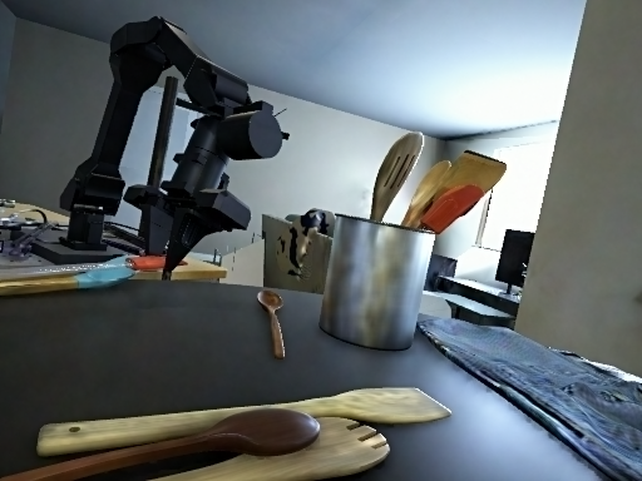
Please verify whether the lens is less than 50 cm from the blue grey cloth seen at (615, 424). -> yes
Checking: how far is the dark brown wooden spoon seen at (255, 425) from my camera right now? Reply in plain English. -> 24.4 cm or so.
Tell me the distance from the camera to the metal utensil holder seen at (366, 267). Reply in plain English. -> About 49.6 cm.
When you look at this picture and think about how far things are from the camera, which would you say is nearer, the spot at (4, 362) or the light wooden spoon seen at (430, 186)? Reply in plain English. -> The spot at (4, 362) is in front.
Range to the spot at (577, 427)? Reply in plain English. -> It's roughly 34.3 cm from the lens.
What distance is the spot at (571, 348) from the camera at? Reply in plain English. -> That's 103.9 cm.
